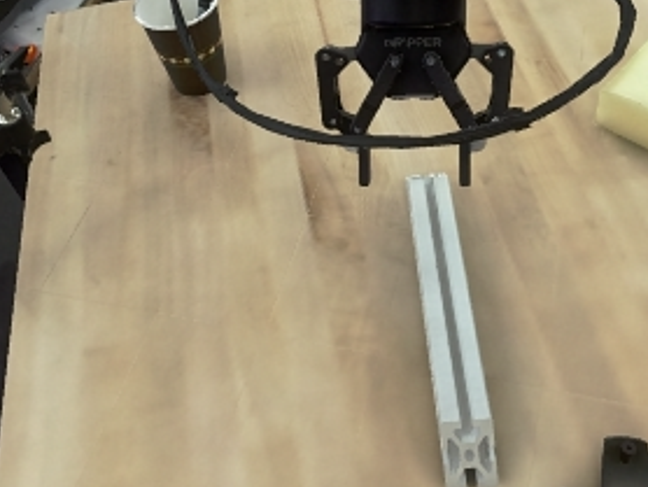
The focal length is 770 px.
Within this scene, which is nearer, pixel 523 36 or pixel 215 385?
pixel 215 385

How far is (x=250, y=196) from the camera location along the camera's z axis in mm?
753

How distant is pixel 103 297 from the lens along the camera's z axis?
704mm

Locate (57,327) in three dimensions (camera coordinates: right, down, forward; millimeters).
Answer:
(-236, 73, 690)

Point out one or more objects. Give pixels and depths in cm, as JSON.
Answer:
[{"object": "silver metal rail", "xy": [446, 346], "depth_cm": 59.2}]

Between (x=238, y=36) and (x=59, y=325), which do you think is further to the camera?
(x=238, y=36)

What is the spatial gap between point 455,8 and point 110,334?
40.0 centimetres

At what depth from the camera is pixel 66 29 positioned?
95.1 cm

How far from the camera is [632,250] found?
665mm

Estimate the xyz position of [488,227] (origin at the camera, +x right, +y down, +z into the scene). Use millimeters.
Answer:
(150, -15, 698)

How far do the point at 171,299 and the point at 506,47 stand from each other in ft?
1.188

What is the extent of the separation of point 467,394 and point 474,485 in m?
0.065

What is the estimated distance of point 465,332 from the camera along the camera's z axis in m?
0.597

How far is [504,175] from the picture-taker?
73.0 cm

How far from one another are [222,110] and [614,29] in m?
0.440

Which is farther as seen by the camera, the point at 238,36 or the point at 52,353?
the point at 238,36

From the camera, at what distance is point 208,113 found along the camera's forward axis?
0.831 m

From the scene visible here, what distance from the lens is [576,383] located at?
60.1cm
